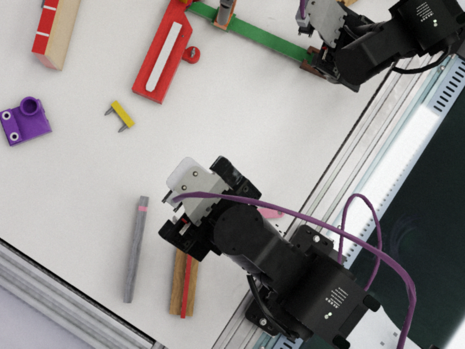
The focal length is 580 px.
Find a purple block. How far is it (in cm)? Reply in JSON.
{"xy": [18, 118], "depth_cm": 104.1}
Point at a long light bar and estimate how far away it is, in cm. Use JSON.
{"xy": [164, 40], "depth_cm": 103.9}
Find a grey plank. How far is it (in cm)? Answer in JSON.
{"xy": [131, 277], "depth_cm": 100.4}
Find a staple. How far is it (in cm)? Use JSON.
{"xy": [122, 115], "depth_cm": 105.0}
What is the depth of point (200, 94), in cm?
106.8
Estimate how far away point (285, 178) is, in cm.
106.4
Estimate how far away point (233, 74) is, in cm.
107.2
